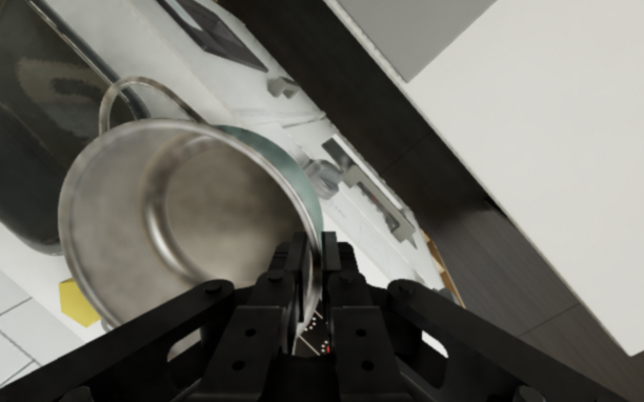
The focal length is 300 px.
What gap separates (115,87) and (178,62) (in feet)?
0.32

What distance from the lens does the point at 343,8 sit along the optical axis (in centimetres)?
29.0

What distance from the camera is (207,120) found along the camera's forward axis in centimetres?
21.8

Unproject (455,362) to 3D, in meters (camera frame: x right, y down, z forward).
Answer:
(0.033, 0.040, 0.075)

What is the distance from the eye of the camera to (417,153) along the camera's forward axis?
73.8 cm

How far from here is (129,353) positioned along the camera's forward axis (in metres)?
0.07

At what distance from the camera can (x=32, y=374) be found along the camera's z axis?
6.4cm

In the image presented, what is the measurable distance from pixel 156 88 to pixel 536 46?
1.051ft

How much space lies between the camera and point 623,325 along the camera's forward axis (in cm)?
34.2

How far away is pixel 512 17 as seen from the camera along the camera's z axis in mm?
275

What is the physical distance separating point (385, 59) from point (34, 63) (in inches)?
13.06

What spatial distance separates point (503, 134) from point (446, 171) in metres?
0.45

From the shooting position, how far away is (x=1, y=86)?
0.982 ft

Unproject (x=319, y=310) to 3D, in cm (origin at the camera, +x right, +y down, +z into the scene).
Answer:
(-0.2, 8.9, 24.6)

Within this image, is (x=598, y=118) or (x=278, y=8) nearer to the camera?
(x=598, y=118)

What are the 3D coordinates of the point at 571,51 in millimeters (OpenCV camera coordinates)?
(227, -136, 276)

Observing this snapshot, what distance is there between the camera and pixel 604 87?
11.03 inches

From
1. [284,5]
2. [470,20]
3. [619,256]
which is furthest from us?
[284,5]

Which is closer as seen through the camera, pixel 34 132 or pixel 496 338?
pixel 496 338

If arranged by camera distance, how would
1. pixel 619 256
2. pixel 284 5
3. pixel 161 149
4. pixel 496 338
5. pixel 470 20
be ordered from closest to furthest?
pixel 496 338, pixel 161 149, pixel 470 20, pixel 619 256, pixel 284 5

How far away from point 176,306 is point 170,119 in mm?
69

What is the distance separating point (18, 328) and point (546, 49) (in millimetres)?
537

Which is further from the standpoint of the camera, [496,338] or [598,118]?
[598,118]
